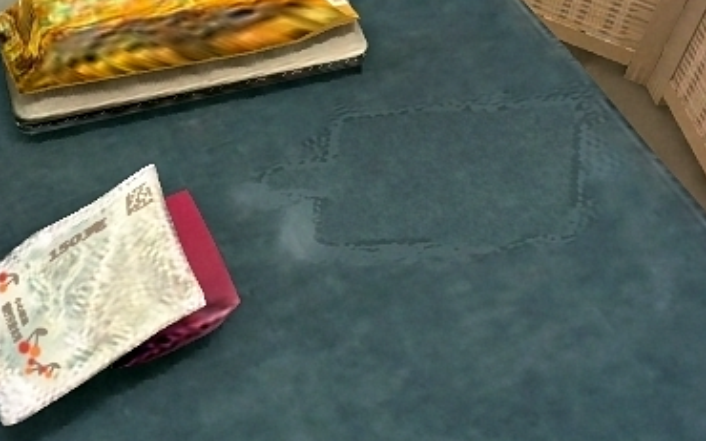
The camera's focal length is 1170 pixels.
The camera sees the point at (23, 56) at a depth of 65 cm.
The estimated depth of the white spouted pouch @ (58, 323) from the camera is 56 cm.
The distance separating the white spouted pouch @ (58, 323) and the point at (622, 98) is roughly 128 cm.
Comparing the point at (199, 283) and the point at (622, 98), the more distant object is the point at (622, 98).
The golden yellow snack package @ (239, 14) lies at roughly 66 cm from the camera.
From where the picture was taken, the point at (121, 210) is about 59 cm away.
From the viewpoint of this photo, the point at (14, 405) is 55 cm away.
From the lens, the point at (56, 249) is about 58 cm away.
